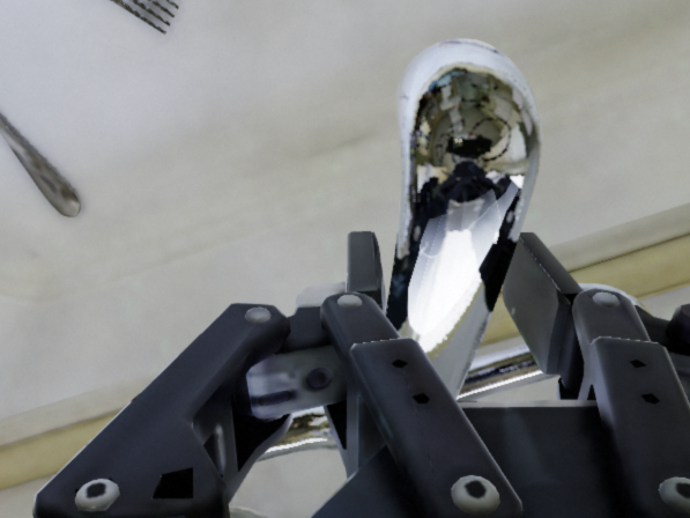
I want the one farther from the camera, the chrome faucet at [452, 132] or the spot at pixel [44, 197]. The spot at pixel [44, 197] is the more distant one.
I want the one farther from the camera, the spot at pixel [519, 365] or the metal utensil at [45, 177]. The metal utensil at [45, 177] is the more distant one.
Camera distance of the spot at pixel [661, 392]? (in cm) It's roughly 9 centimetres from the lens.
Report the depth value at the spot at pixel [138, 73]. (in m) It's 0.47 metres away.
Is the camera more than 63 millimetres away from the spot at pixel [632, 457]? Yes.
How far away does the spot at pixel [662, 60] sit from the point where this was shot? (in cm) Close to 47 centimetres.
